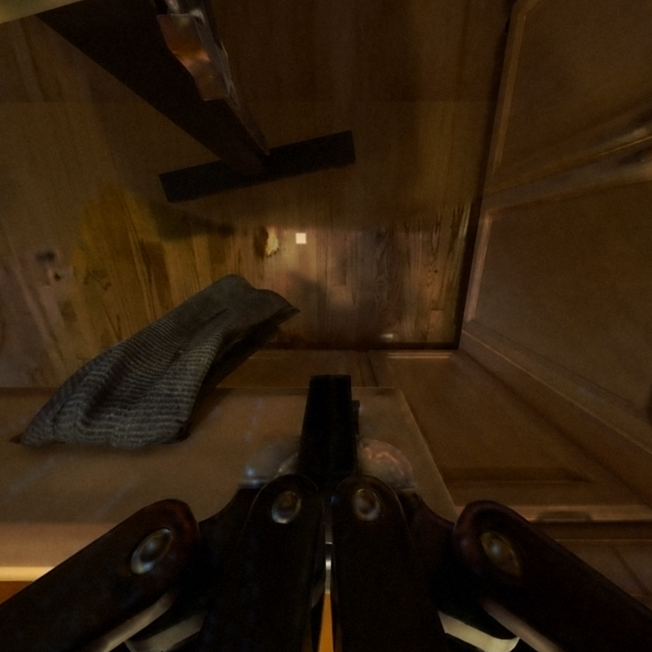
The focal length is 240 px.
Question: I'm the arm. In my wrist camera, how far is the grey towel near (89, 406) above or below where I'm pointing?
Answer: Offset is 0.045 m down.

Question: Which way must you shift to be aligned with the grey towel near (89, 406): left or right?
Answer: Easy: left.

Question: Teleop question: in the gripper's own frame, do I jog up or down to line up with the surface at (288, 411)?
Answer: Go down.

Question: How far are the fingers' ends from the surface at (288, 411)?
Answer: Distance is 0.125 m.

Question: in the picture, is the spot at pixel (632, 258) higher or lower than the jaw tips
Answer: In the picture, the spot at pixel (632, 258) appears higher than the jaw tips.

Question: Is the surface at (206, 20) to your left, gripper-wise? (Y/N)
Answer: Y

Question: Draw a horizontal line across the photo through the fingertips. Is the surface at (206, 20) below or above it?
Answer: The surface at (206, 20) appears above the fingertips in the photo.

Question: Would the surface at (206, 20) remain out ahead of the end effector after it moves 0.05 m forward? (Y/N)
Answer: Y

